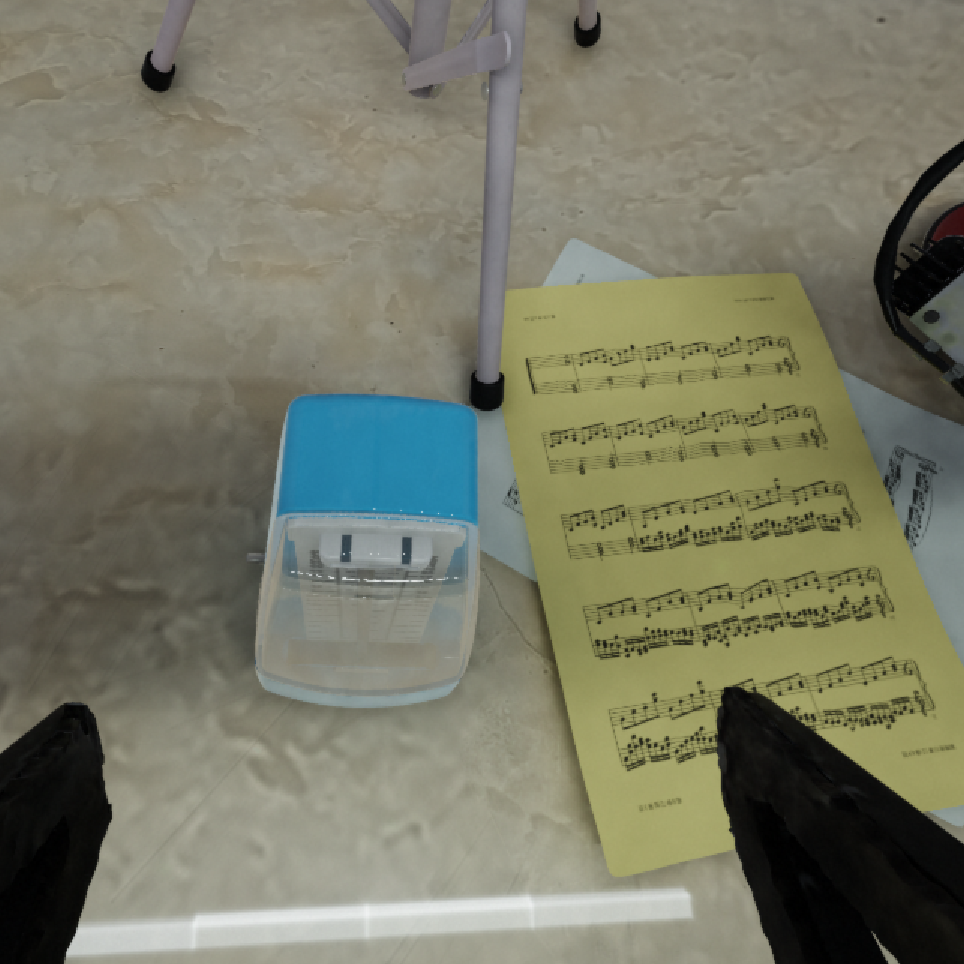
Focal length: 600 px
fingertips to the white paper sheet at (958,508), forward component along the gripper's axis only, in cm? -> Still 21.7 centimetres.
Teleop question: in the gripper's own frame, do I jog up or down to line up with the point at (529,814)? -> Shift down.
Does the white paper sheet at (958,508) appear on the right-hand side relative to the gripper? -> Yep
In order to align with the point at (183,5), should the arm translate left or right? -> Left, as far as I can tell.
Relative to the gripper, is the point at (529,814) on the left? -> Nope
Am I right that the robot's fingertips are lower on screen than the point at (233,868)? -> Nope.
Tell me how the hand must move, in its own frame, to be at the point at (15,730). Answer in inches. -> Go 6.9 inches to the left, 6.2 inches down and 4.4 inches forward.
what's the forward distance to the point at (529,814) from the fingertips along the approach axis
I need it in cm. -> About 9.7 centimetres along the axis.
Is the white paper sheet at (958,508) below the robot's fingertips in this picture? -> Nope.
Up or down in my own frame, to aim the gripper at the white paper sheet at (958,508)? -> Move the gripper down.
